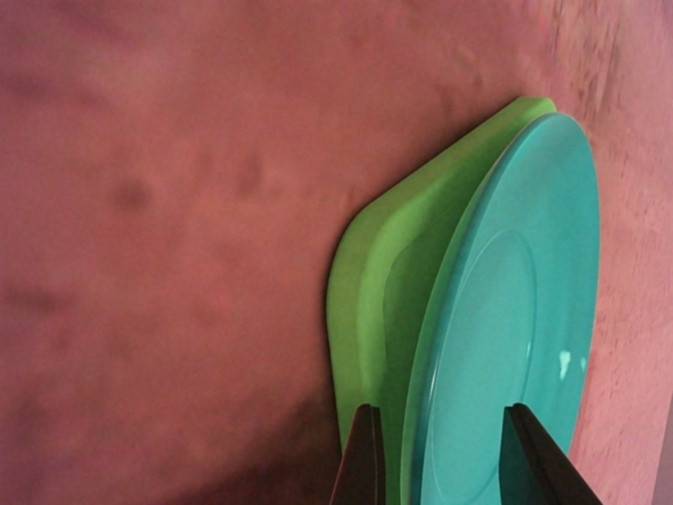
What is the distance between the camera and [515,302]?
152 mm

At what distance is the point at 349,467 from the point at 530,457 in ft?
0.070

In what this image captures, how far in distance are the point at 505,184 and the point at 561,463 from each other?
0.190 ft

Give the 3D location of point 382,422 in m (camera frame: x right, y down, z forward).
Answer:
(0.007, 0.025, 0.110)

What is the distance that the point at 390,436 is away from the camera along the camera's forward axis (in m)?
0.113

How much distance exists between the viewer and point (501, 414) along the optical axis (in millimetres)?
156

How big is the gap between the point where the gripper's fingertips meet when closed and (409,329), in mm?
20

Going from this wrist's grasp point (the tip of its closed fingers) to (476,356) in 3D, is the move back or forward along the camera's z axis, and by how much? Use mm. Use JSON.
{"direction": "forward", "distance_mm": 36}

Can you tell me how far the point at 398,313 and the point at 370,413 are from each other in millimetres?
20

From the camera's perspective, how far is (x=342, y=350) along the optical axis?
10.3 cm

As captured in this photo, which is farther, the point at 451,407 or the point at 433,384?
the point at 451,407

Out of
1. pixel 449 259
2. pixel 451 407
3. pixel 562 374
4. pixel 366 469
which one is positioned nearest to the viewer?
pixel 366 469

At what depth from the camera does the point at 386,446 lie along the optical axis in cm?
11.2

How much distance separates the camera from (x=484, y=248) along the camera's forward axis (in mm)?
130

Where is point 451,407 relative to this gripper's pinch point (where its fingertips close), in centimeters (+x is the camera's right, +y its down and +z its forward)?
(0.6, 0.1, 2.8)

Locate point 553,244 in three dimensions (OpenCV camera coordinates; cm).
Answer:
(4.8, -0.2, 16.4)

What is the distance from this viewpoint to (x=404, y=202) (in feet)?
0.350

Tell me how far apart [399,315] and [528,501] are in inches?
1.36

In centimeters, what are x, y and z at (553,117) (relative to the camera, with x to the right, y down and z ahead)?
(3.7, -2.3, 12.6)

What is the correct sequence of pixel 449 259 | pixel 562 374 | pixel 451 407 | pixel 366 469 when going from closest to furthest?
1. pixel 366 469
2. pixel 449 259
3. pixel 451 407
4. pixel 562 374

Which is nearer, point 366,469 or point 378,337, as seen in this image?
point 366,469

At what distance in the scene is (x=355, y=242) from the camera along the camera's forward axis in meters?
0.101

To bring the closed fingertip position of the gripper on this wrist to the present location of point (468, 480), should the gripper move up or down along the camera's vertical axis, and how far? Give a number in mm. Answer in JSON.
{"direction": "down", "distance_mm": 18}

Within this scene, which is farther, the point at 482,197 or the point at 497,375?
the point at 497,375

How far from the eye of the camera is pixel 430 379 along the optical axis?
0.097 metres

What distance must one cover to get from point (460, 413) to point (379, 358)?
0.035 metres
